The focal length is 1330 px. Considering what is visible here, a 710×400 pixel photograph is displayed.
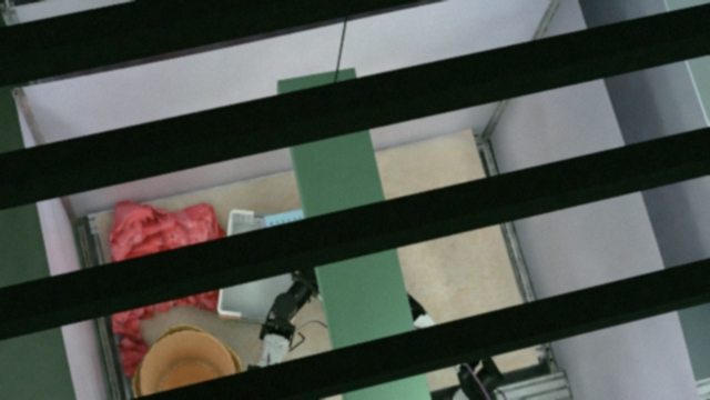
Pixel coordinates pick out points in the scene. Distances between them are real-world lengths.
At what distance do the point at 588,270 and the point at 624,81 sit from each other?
49.4 centimetres

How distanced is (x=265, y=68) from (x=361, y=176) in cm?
133.7

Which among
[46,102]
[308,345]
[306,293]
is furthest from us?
[308,345]

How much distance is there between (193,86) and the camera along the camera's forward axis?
3088mm

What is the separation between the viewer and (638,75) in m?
3.302

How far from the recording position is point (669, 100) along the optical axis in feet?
10.328

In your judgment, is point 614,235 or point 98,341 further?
point 98,341

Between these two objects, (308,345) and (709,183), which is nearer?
(709,183)

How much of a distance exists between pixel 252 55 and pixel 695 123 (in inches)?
40.21

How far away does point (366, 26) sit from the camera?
9.928 feet

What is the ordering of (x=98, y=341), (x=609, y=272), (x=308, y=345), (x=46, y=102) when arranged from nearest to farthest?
(x=46, y=102) < (x=609, y=272) < (x=308, y=345) < (x=98, y=341)

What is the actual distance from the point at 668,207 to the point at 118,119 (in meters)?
1.367

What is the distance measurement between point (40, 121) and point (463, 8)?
101.2cm

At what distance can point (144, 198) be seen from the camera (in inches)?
148.62

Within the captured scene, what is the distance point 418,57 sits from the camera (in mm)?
3288

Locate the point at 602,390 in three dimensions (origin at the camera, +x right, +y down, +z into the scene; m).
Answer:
(0.640, 0.491, 3.426)

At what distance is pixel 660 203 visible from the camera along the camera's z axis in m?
3.347

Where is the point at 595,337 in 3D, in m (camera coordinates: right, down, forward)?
(0.616, 0.352, 3.409)

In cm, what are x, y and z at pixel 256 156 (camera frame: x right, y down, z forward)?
(-27.1, -12.1, 366.8)

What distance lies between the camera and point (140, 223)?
3.670m

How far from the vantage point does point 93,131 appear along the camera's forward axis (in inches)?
126.19

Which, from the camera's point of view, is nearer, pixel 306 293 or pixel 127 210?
pixel 306 293

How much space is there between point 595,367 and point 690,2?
1.289m
